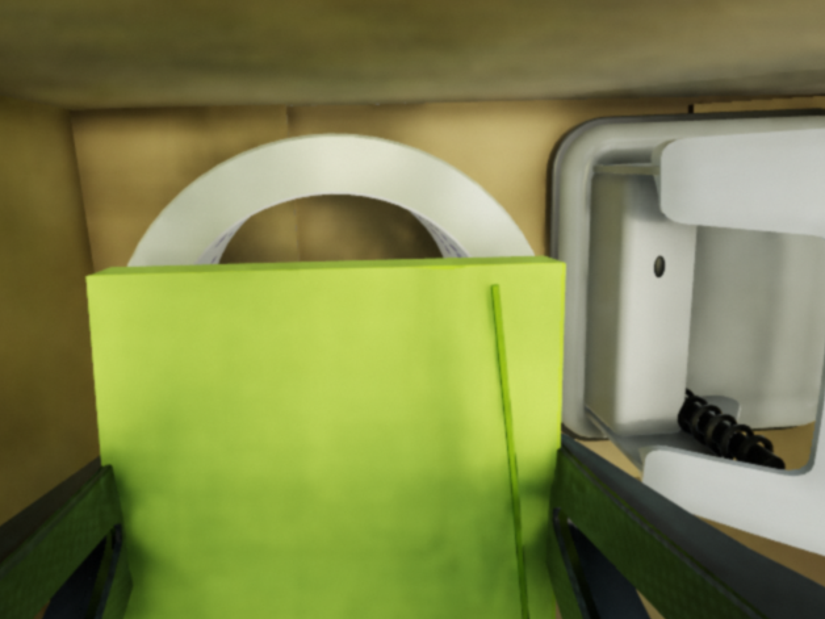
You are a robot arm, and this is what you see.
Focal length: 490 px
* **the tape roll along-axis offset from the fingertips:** 3 cm
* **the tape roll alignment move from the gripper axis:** 3 cm left and 3 cm up
